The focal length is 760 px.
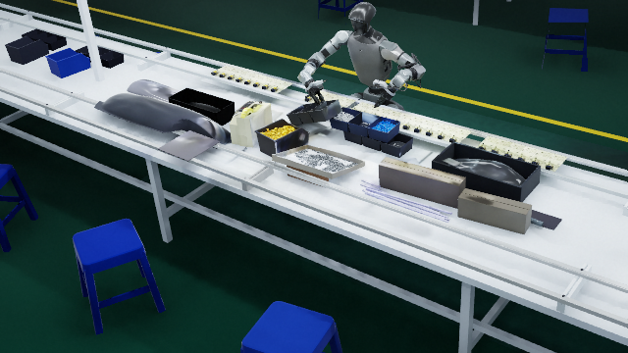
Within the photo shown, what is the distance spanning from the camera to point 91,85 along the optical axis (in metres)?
4.623

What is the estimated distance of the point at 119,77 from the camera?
4.696m

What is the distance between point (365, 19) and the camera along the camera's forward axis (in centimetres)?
378.0

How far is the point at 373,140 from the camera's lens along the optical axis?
3.710 metres

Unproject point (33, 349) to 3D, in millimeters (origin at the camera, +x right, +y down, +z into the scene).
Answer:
(-1363, 843, 3698)

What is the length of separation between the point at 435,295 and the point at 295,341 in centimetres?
103.4

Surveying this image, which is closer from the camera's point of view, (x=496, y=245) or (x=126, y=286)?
(x=496, y=245)

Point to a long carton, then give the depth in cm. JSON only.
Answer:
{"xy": [442, 186], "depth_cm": 324.9}

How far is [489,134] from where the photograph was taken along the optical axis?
366.6 centimetres

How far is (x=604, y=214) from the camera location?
3163 millimetres

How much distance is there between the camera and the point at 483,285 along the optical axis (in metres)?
2.855

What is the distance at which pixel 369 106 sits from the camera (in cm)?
401.0

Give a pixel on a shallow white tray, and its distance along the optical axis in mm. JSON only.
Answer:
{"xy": [290, 164], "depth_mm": 3498}

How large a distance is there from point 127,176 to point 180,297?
0.997 meters

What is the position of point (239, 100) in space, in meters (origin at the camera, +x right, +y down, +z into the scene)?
(-0.420, -0.431, 4.312)

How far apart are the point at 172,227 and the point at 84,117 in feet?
2.663

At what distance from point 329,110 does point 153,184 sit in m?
1.111

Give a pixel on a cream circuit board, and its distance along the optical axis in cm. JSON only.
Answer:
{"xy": [547, 164], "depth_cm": 338.0}

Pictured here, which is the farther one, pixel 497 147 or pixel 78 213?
pixel 78 213

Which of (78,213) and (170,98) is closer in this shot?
(170,98)
